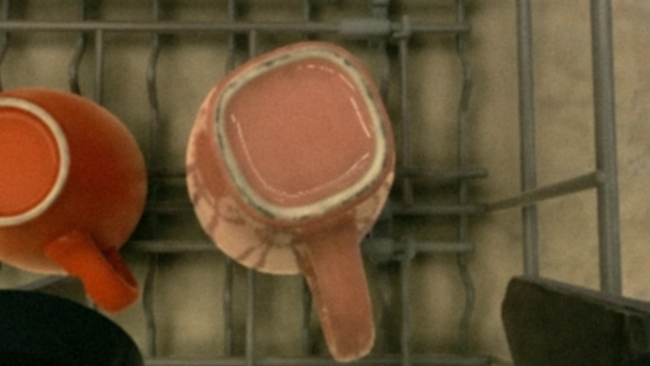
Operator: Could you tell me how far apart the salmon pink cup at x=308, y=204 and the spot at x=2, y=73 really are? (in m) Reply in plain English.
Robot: That's roughly 0.166 meters.
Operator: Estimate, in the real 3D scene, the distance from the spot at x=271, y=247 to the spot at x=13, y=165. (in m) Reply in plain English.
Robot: It comes to 0.081 meters.
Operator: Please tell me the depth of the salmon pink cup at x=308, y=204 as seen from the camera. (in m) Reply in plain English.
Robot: Maybe 0.177 meters.
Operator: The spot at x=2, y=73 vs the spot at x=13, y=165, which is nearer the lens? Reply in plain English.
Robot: the spot at x=13, y=165
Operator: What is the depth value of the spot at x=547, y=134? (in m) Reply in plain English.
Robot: Looks like 0.291 meters.
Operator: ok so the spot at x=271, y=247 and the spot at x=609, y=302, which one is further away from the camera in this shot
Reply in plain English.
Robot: The spot at x=271, y=247 is deeper.
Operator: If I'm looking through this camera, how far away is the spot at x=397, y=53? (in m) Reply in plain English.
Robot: Depth: 0.290 meters.
